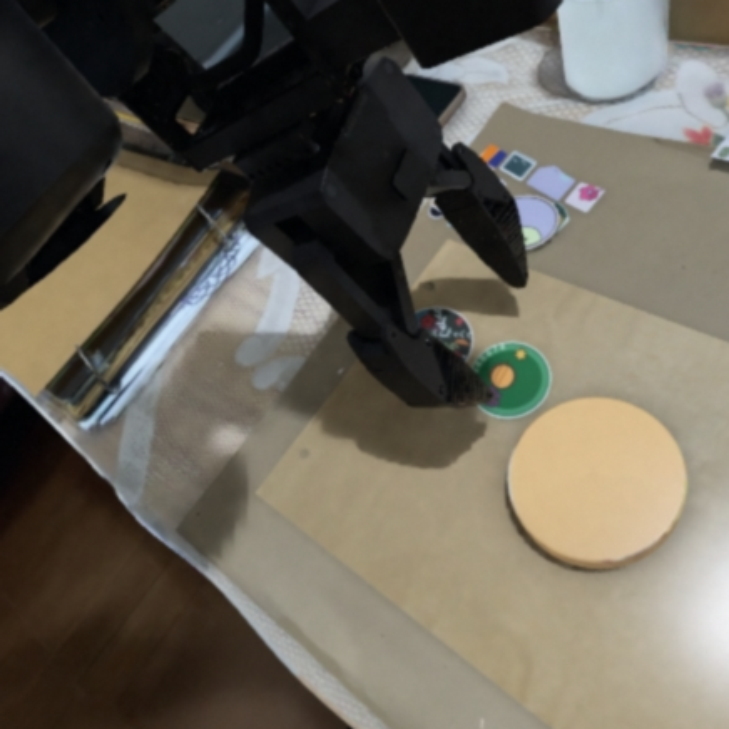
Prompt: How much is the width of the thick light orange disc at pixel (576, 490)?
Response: Approximately 9.2 centimeters.

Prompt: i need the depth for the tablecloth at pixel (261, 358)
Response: Close to 45.8 centimeters.

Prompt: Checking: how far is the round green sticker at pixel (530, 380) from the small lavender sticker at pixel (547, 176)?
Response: My estimate is 17.4 centimeters.

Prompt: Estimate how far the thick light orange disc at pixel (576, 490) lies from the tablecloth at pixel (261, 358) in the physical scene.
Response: Estimated: 26.2 centimeters.

